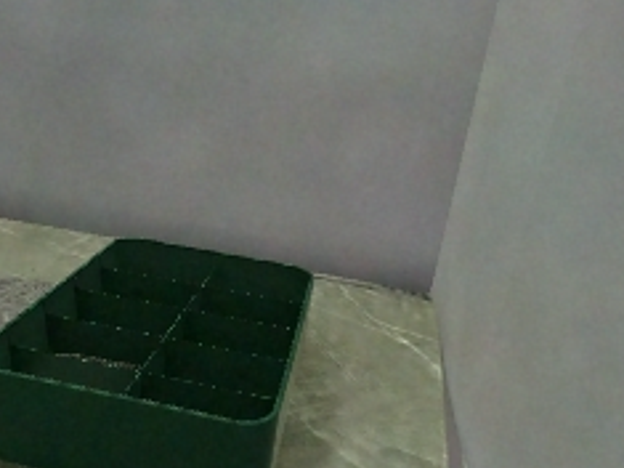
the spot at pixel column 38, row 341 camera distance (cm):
52.9
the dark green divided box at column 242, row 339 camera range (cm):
59.1
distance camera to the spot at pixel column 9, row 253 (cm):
80.3
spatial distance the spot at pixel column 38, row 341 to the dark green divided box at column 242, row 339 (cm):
19.0
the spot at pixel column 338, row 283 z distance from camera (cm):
87.9
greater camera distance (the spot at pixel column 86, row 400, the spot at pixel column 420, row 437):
spot at pixel column 420, row 437
